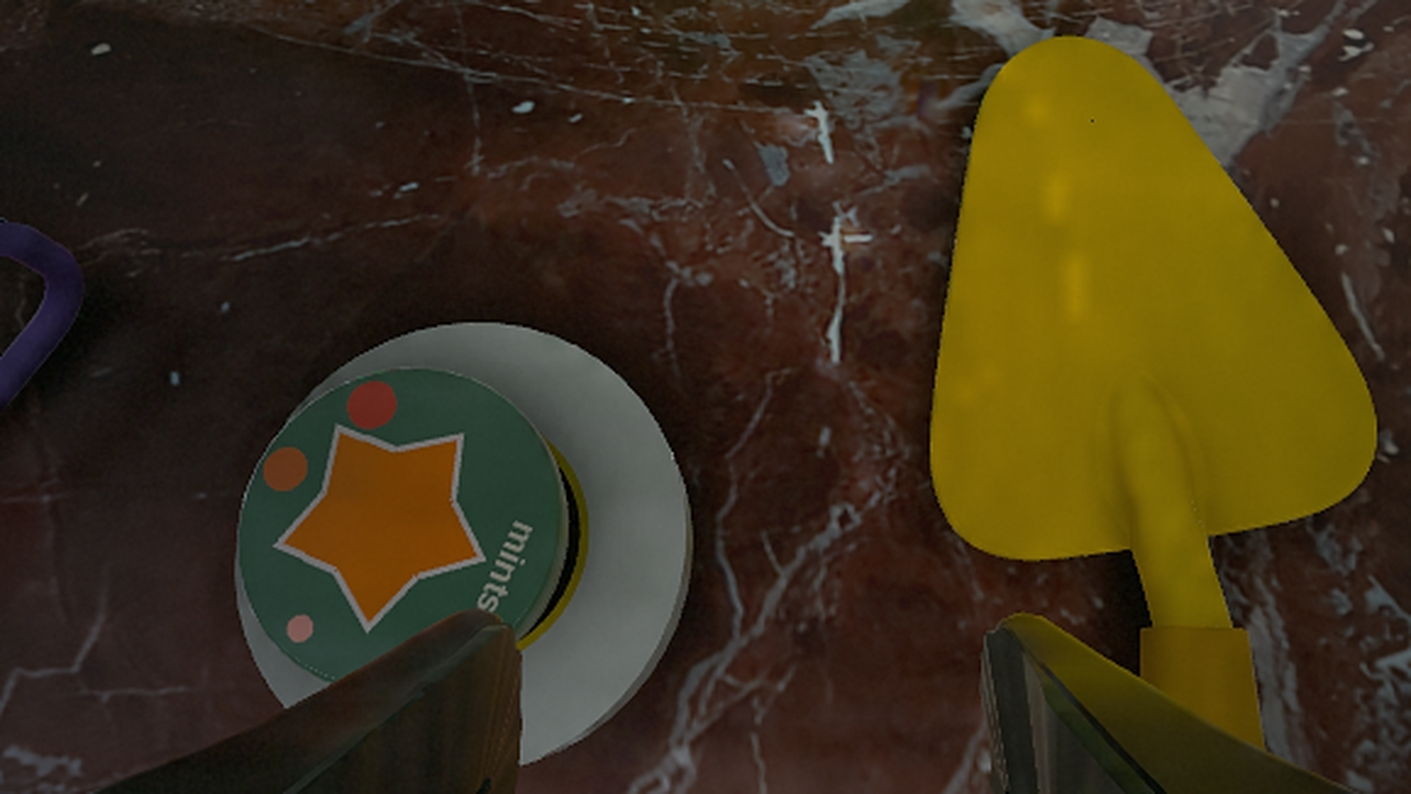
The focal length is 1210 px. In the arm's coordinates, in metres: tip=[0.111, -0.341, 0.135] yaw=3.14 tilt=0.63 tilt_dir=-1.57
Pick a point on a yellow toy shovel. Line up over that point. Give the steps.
Yellow toy shovel: at (1085, 262)
Going straight down, the gripper lands at: (765, 693)
Offset right in the picture ≈ 0.057 m
Offset up in the picture ≈ 0.073 m
Picture right, in the arm's axes = (cos(yaw), sin(yaw)) = (cos(3.14), sin(3.14)) = (-1.000, 0.002)
Picture up, in the arm's axes = (-sin(yaw), cos(yaw)) = (-0.002, -1.000)
Move = offset right * picture right + offset up * picture up = 0.057 * (-1.000, 0.002) + 0.073 * (-0.002, -1.000) = (-0.057, -0.073) m
Target = tip + move = (0.111, -0.341) + (-0.057, -0.073) = (0.054, -0.414) m
Length of the move = sqrt((-0.057)^2 + (-0.073)^2) = 0.093 m
Lined up already (within 0.02 m)? 0.093 >= 0.02, so no
